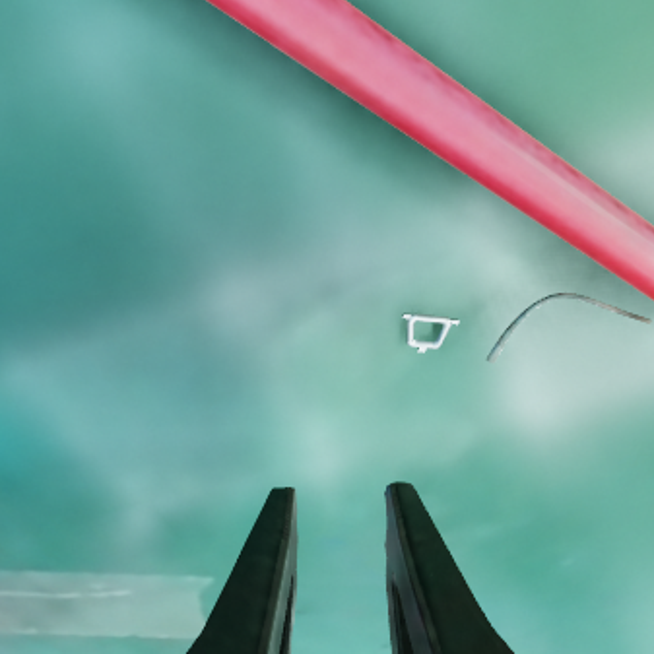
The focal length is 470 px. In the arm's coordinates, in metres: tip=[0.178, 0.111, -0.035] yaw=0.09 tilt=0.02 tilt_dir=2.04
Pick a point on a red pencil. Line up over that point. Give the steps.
Red pencil: at (466, 144)
Going straight down, the gripper lands at: (339, 413)
Error right in the image ≈ 0.020 m
Error up in the image ≈ 0.068 m
Image right, in the arm's axes = (cos(yaw), sin(yaw)) = (cos(0.09), sin(0.09)) = (0.996, 0.090)
Image up, in the arm's axes = (-sin(yaw), cos(yaw)) = (-0.090, 0.996)
Move = error right × image right + error up × image up = 0.020 × (0.996, 0.090) + 0.068 × (-0.090, 0.996) = (0.014, 0.070) m
Goal = tip + move = (0.178, 0.111) + (0.014, 0.070) = (0.192, 0.181) m
Distance to move = √(0.014² + 0.070²) = 0.071 m
Lined up to begin with (within 0.02 m)? 0.071 ≥ 0.02, so no
